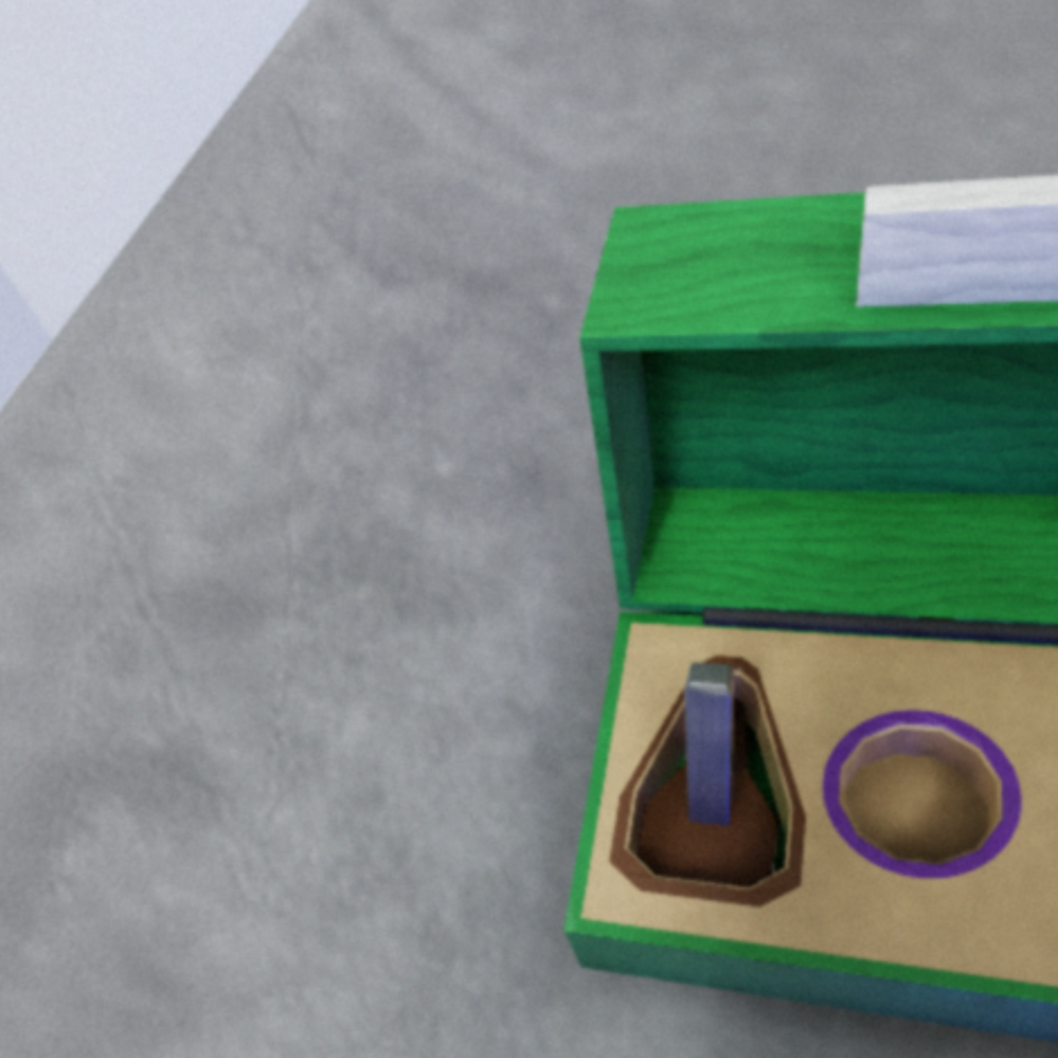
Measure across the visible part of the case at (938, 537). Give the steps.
True span ≈ 13.5 cm
Edge pixels: (928, 1021), (947, 182)
Apparent span = sqrt((947 - 928)^2 + (1021 - 182)^2) = 839 px
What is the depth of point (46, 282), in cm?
113.9
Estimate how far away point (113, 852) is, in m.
0.270
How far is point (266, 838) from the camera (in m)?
0.262
